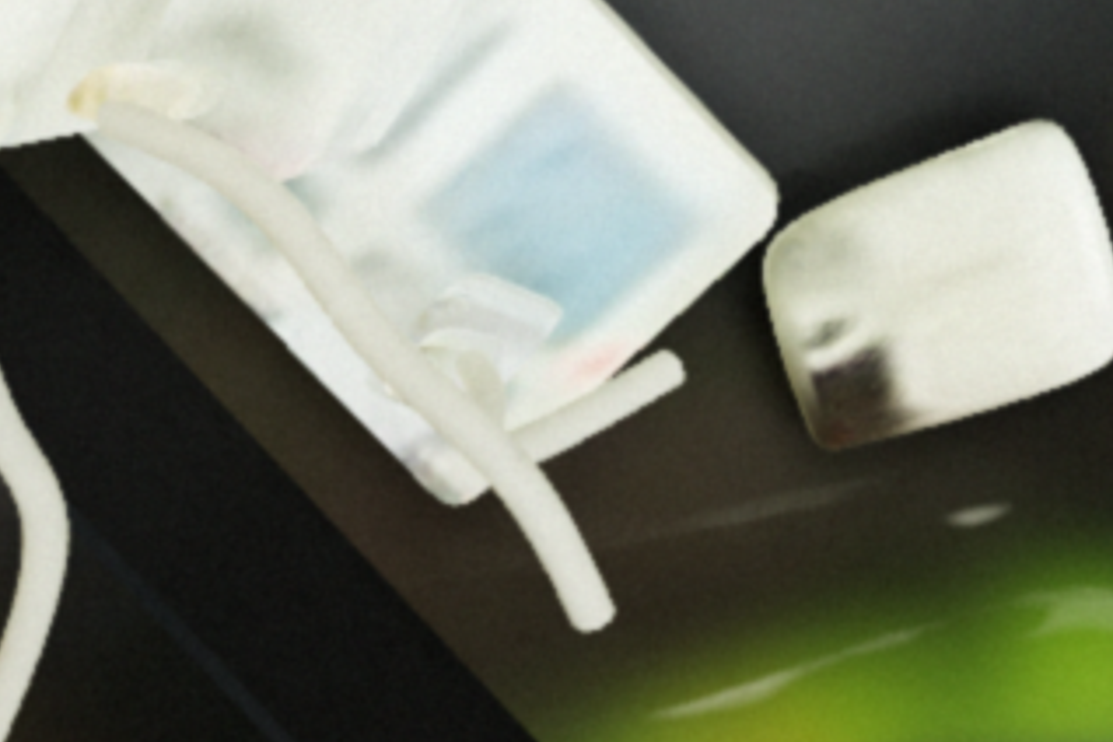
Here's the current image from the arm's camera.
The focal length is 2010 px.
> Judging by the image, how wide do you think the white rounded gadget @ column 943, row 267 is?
54 millimeters
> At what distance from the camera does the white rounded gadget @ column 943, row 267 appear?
320 millimeters
